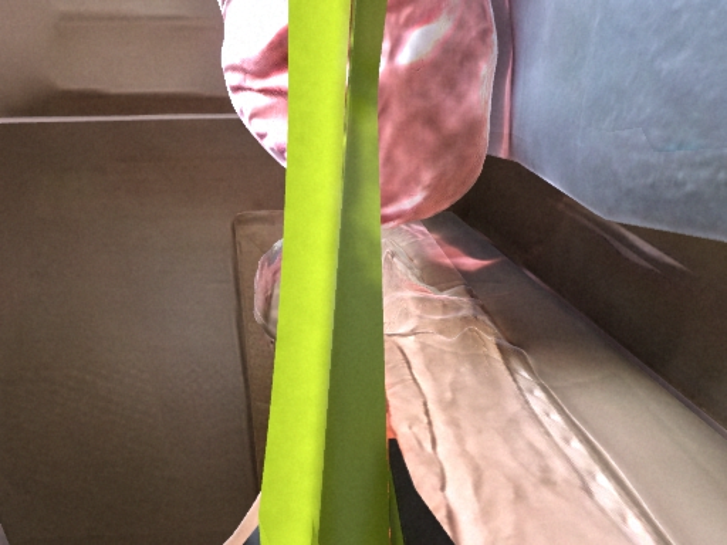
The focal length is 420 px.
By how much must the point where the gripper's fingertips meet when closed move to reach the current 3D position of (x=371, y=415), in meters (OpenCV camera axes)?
(0.006, -0.019, 0.005)

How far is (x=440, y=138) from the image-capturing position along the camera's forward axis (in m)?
0.431

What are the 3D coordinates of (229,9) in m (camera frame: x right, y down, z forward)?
(-0.184, -0.361, 0.572)

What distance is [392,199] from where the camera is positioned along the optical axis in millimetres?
479

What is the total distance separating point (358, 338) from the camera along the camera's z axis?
0.187 metres

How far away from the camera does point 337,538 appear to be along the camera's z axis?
0.134 metres

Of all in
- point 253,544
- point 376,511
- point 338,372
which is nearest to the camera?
point 253,544

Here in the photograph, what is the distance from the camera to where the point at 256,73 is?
0.526 metres

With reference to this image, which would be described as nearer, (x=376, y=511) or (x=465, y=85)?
(x=376, y=511)

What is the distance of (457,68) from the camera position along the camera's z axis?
1.388ft

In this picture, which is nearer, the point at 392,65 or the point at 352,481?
the point at 352,481

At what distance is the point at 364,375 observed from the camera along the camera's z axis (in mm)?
175

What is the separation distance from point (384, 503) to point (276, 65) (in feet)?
1.601

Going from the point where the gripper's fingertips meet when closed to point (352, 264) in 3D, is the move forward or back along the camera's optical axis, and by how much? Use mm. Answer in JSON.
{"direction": "forward", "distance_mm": 58}

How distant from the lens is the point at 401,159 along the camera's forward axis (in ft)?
1.461

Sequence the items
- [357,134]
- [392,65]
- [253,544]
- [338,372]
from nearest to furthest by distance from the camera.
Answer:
[253,544] → [338,372] → [357,134] → [392,65]

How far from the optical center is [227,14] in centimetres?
58.5

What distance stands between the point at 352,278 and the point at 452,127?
28.6 cm

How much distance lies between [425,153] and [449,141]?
0.093 feet

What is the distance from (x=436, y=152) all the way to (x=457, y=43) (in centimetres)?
10.9

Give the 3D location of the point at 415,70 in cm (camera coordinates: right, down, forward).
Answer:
(5.2, -20.2, 41.7)

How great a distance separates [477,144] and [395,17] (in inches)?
5.83

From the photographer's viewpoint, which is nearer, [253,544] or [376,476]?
[253,544]

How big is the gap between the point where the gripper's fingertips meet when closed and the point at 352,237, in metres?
0.118

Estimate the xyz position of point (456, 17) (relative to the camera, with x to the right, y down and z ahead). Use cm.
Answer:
(9.4, -25.8, 42.2)

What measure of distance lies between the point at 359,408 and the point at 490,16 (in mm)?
449

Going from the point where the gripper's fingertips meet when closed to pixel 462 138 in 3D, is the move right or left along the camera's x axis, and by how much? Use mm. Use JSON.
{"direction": "right", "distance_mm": 106}
